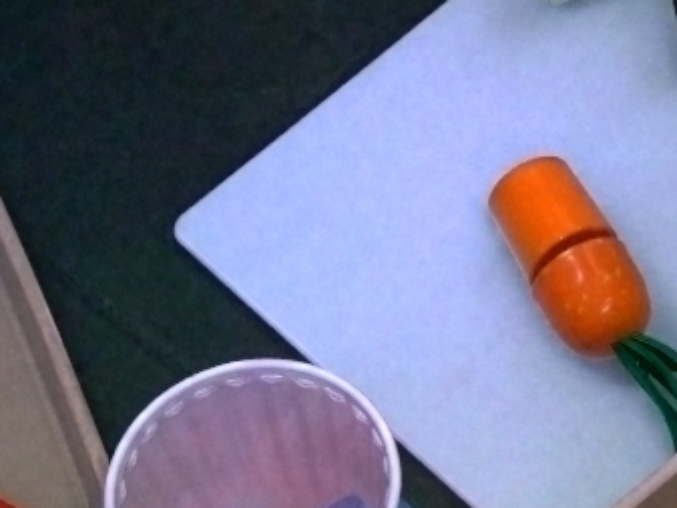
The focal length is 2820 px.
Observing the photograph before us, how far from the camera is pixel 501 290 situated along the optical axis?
1.085 m

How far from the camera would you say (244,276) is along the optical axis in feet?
3.634

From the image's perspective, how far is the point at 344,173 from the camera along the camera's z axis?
3.697ft

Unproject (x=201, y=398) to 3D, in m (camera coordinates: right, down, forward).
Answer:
(-0.047, 0.050, 0.965)

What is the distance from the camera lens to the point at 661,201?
3.595ft

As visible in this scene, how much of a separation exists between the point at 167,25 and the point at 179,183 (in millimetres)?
82

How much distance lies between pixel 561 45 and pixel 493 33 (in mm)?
29

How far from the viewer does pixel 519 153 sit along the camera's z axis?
3.671 ft

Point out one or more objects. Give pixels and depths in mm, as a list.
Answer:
- orange toy carrot [615,302]: 1030 mm

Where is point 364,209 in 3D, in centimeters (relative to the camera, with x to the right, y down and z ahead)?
(1.0, -1.7, 111.6)

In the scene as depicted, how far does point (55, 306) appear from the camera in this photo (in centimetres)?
112.1

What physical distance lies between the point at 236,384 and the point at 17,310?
0.179 metres

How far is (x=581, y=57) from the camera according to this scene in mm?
1140

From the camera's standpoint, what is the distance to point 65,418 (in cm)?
108.3
